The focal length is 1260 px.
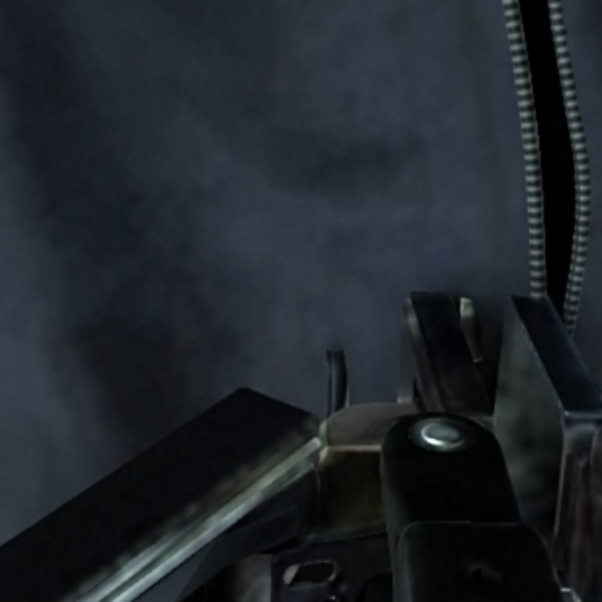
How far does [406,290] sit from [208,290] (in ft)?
0.093

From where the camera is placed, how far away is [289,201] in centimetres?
17.1

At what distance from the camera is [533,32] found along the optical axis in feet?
0.569

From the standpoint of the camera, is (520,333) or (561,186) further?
(561,186)

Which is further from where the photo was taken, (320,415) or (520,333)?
(320,415)

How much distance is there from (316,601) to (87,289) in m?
0.061

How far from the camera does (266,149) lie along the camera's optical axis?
0.555ft

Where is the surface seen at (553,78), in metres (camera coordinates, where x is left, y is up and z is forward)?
(-0.036, 0.031, 0.177)

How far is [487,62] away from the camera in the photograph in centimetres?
15.8

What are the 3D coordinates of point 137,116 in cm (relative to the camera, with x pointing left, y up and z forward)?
(2.1, 2.4, 16.1)

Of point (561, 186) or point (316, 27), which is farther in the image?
point (561, 186)

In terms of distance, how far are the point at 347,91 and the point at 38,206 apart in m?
0.044

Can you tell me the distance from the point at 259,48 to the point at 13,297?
1.77 inches

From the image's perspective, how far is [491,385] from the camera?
0.567ft

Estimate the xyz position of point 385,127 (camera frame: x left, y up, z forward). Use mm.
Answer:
(-11, 23, 169)

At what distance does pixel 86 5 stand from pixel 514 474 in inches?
3.10

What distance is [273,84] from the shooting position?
6.54 inches

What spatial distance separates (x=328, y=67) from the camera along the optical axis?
0.165 m

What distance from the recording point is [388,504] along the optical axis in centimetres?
11.7

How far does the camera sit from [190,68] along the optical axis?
16.0 centimetres

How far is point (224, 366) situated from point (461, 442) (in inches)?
2.61
